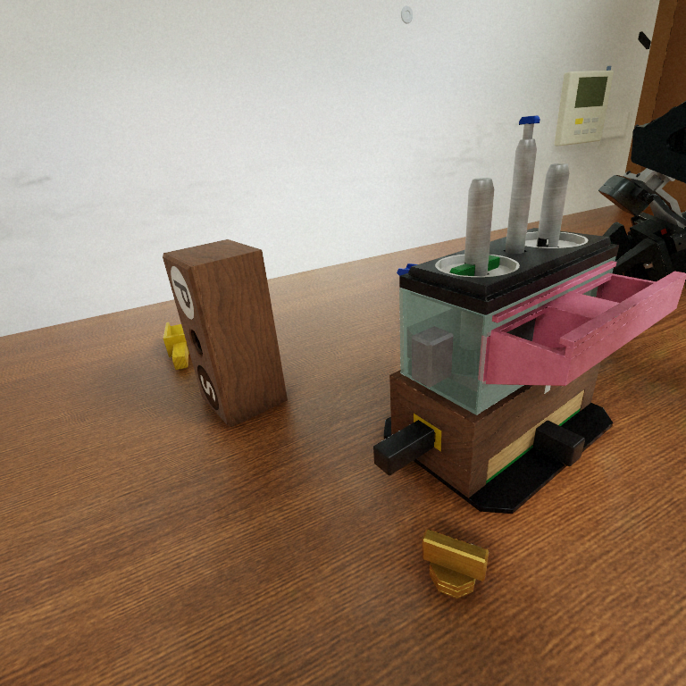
What's nearer the camera in this picture, the cover at 247,375 or the post at 518,212?
the post
Camera-to-pixel 344,607 range?
18.4 cm
how far is it the black rectangular tray at 471,293 to the bar at 405,439
8.8 cm
Work out how far pixel 446,500 is from the camera's viewpoint.
23.2 cm
Is the pink open-top container at 563,325 located more distant from the camera compared to pixel 289,287?
no
